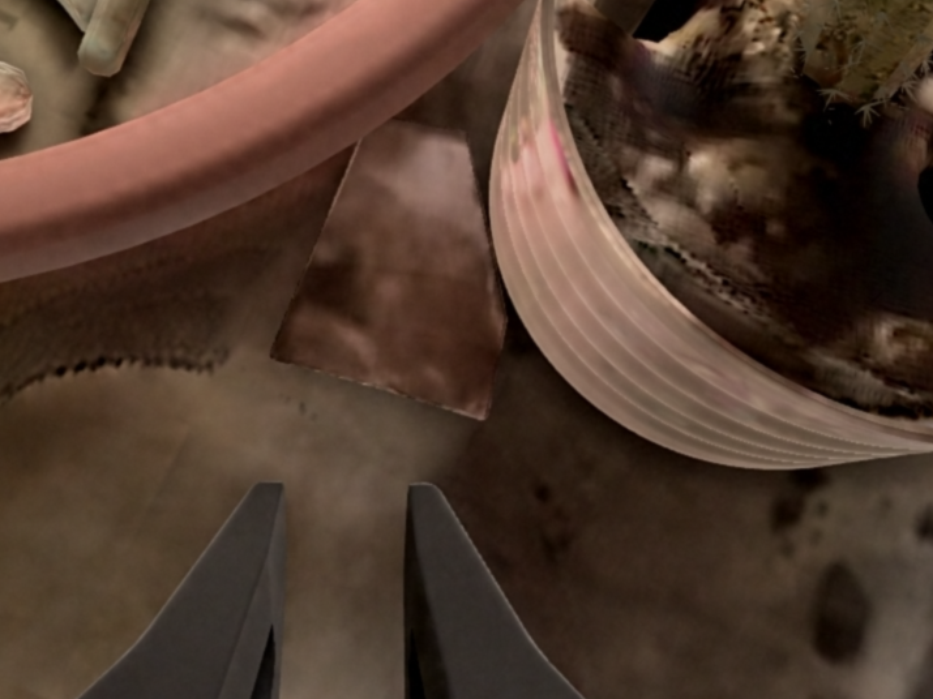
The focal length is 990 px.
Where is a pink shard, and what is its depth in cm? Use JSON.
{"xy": [364, 297], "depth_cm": 16.1}
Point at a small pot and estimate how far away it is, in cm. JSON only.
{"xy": [762, 80], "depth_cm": 12.1}
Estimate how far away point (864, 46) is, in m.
0.109
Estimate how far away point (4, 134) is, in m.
0.119
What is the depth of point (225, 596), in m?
0.081
